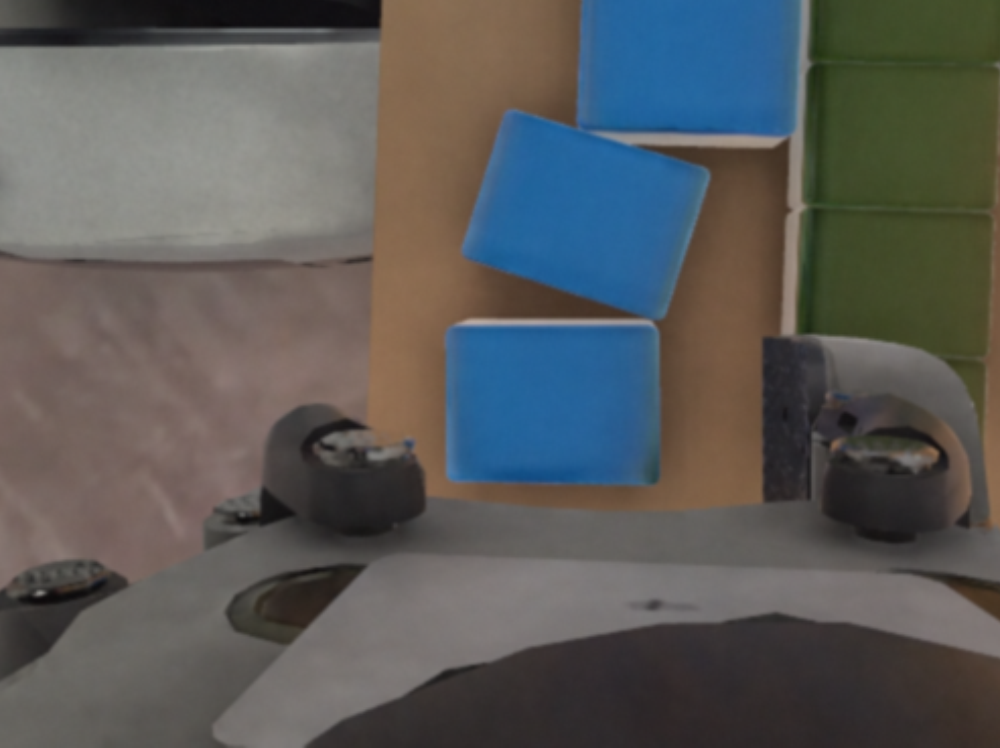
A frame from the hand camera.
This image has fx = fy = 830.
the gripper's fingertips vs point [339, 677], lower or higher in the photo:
higher
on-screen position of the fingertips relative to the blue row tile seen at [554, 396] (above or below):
below
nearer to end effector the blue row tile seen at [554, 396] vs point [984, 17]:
blue row tile seen at [554, 396]
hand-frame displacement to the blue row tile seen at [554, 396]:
0.1 inches left, 0.5 inches up and 0.5 inches forward
